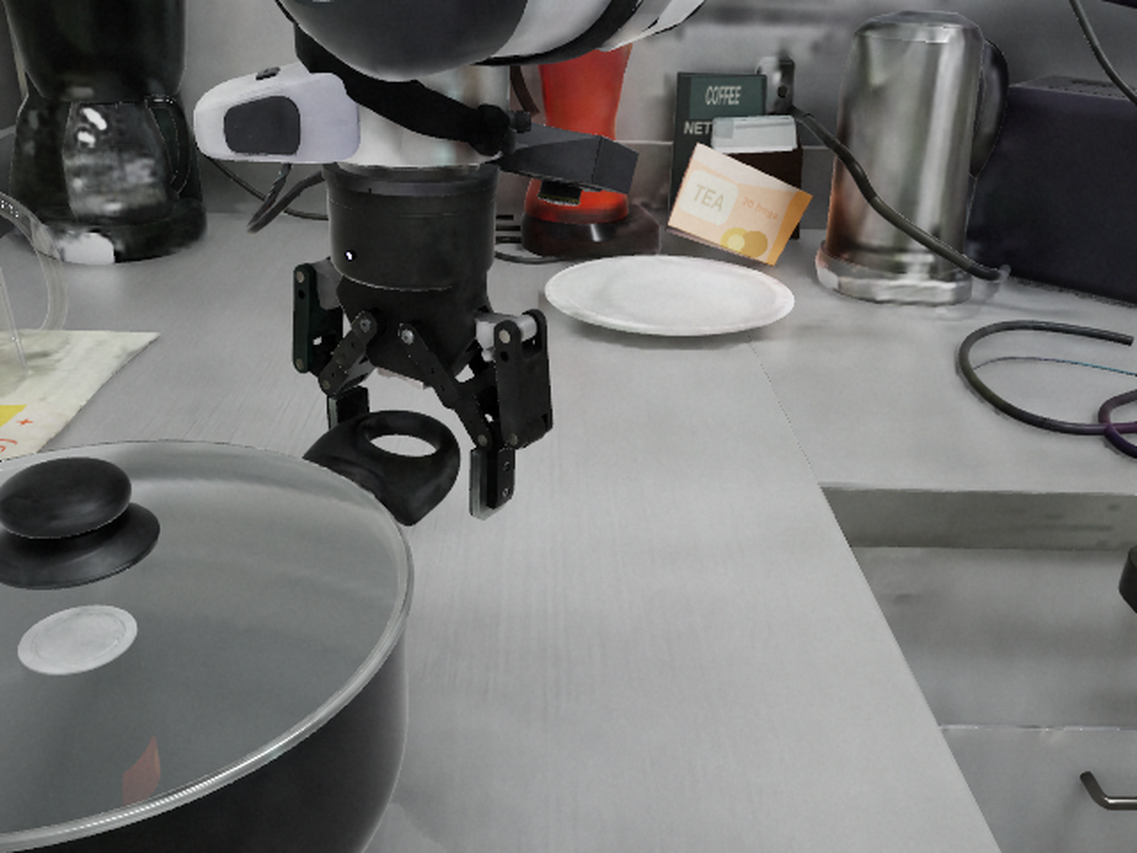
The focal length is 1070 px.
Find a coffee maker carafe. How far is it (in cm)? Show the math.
Pixel: (114, 176)
Edge pixels: (64, 166), (190, 157)
Span in the image = √((190 − 64)² + (166 − 157)²) = 126 px
Physical span ≈ 12.2 cm
Distance from the camera = focal length × physical span ÷ span in the image = 1070 × 12.2 ÷ 126 = 103.6 cm
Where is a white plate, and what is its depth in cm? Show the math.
Pixel: (652, 306)
Edge pixels: (545, 295), (794, 295)
Span in the image = 794 − 545 = 249 px
Physical span ≈ 23.5 cm
Distance from the camera = focal length × physical span ÷ span in the image = 1070 × 23.5 ÷ 249 = 101.0 cm
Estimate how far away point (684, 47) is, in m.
1.229
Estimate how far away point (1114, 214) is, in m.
1.056
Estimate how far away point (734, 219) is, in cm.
116.1
